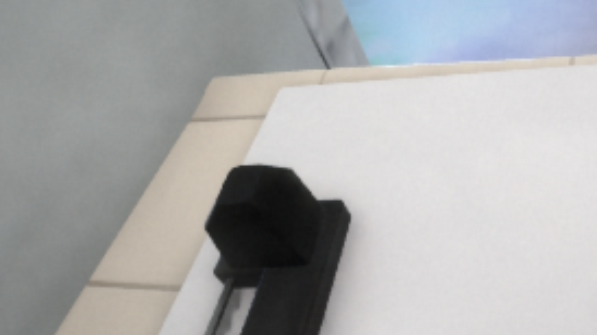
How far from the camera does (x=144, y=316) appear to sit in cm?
32.2

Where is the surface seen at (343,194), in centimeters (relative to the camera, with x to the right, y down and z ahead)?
(2.4, 1.3, 30.6)

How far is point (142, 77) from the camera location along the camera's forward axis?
0.380 metres

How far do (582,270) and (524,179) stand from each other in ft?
0.175

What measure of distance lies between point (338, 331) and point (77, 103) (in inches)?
7.18

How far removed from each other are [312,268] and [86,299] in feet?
0.446

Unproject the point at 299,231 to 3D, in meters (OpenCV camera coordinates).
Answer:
(0.003, 0.026, 0.265)

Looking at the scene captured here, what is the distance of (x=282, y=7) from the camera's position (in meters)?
0.503

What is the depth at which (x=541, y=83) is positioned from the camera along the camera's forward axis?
0.296m

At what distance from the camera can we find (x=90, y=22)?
13.73 inches

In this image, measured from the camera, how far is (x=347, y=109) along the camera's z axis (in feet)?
1.136

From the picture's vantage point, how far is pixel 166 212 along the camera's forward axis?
365 mm

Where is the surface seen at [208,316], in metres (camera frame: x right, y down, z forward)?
(-0.035, 0.064, 0.294)

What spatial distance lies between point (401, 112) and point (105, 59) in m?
0.162

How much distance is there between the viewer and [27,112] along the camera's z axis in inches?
12.68

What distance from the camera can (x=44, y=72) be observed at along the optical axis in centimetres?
32.8
